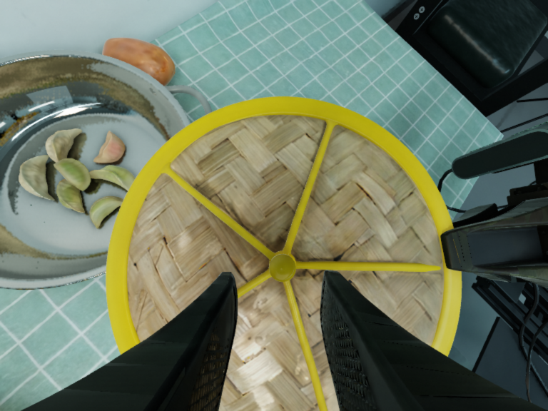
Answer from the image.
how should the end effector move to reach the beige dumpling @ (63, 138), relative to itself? left by 27cm, up by 5cm and forward by 24cm
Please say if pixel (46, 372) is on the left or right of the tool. left
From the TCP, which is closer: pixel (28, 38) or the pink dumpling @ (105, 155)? the pink dumpling @ (105, 155)
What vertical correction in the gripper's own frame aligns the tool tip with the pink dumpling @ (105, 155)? up by 3cm
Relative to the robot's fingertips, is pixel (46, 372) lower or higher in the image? lower
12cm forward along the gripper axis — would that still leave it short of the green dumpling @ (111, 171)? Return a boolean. true
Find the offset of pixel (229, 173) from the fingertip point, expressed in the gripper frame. left by 3cm, up by 4cm and forward by 7cm
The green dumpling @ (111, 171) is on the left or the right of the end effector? left
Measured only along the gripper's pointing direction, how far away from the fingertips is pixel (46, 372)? 12cm
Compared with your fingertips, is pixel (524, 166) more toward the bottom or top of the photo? top
